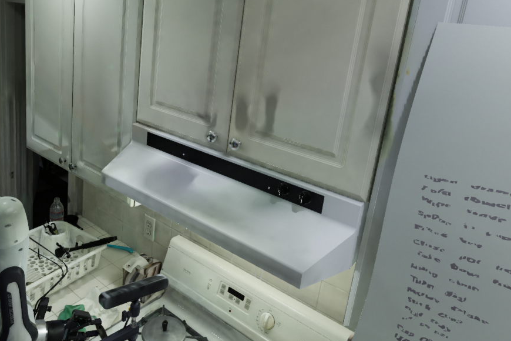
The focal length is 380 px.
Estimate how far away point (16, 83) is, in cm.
251.7
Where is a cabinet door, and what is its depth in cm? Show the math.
Pixel: (326, 43)
Edge pixels: (243, 17), (399, 51)
Size in the image = √((399 - 243)² + (51 - 17)²) = 160 px
True size ≈ 37.5 cm
Depth = focal length · true size / size in the image = 380 · 37.5 / 160 = 89.1 cm
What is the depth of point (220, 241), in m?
0.871
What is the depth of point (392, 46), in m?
0.747
